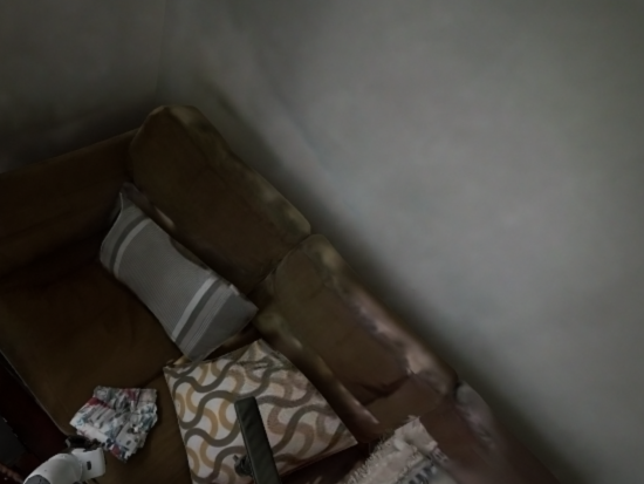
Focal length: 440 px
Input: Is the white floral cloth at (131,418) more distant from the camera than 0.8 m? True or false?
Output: True.
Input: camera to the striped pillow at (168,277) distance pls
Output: 1.43 m.
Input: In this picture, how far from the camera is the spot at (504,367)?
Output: 1.65 m.
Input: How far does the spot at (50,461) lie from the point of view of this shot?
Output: 0.91 m.
